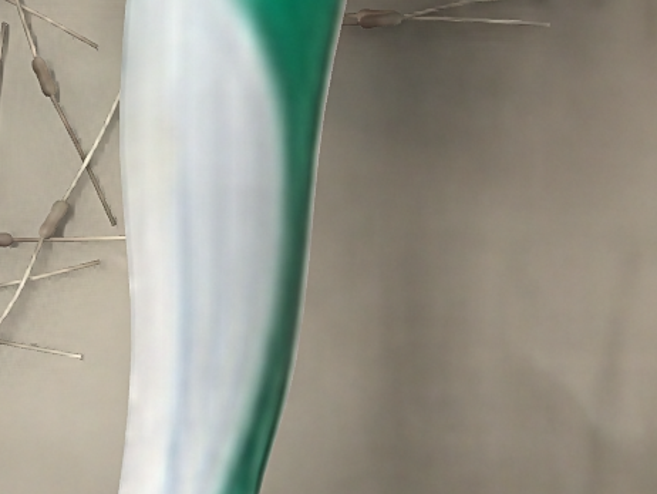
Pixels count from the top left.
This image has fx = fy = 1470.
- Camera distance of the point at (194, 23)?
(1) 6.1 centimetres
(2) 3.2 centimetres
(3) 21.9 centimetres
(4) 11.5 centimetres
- (4)
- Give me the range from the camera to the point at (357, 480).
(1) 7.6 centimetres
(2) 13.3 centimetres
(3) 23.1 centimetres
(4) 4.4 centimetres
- (3)
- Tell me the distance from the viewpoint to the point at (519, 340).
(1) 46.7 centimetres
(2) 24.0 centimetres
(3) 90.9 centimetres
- (2)
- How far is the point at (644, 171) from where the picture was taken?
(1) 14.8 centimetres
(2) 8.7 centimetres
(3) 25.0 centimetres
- (3)
